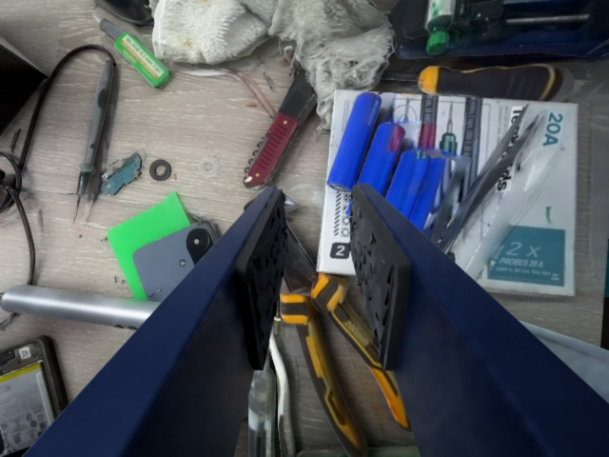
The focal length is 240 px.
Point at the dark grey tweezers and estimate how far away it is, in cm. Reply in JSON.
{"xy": [497, 161], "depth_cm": 16.6}
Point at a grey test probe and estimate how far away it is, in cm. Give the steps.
Location: (105, 96)
Edge pixels: (82, 195), (107, 57)
Span in the image = √((107 − 82)² + (195 − 57)²) = 140 px
Real span ≈ 12.3 cm
Depth = focal length × real span / span in the image = 240 × 12.3 / 140 = 21.1 cm
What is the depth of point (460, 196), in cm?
17.0
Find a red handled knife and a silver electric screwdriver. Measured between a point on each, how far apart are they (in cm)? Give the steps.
Red handled knife: pixel (299, 107), depth ≈ 19.3 cm
Silver electric screwdriver: pixel (87, 307), depth ≈ 18.2 cm
Gap in the image plane ≈ 22.2 cm
Depth gap = 19.3 − 18.2 = 1.1 cm
Distance = √(gap in the image plane² + depth gap²) = √(22.2² + 1.1²) = 22.2 cm
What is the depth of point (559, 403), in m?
0.018
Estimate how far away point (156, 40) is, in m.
0.191
